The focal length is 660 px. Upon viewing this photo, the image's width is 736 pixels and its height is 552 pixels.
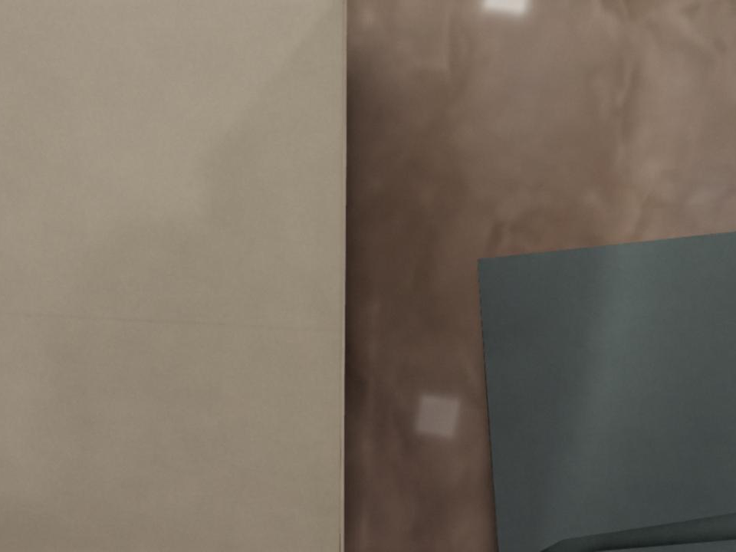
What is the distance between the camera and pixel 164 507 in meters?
0.21

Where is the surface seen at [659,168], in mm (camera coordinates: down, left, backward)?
(-33, -90, -211)

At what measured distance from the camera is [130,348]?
19.9 centimetres

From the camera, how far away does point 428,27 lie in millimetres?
199

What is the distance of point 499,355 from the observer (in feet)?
0.72

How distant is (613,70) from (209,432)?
6.57 inches

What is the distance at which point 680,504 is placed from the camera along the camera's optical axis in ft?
0.76

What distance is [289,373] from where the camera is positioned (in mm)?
197

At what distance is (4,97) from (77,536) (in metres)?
0.15

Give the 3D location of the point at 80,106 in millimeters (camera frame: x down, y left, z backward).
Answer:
(-47, 81, -179)

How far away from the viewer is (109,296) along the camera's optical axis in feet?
0.64

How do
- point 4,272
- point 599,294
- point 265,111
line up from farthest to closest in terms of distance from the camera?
point 599,294, point 4,272, point 265,111

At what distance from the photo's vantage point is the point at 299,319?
0.630 feet

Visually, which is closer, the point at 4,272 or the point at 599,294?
the point at 4,272

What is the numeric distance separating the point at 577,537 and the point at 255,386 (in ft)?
0.41

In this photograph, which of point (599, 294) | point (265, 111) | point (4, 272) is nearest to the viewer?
point (265, 111)

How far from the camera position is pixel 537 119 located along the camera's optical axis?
0.21 metres

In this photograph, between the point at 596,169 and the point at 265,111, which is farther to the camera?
the point at 596,169

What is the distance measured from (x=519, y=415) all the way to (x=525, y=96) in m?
0.10

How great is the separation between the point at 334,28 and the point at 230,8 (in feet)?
0.09

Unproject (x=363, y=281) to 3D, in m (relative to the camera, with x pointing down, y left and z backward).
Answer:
(0.002, 0.002, -0.214)

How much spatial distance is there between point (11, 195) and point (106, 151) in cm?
3.4
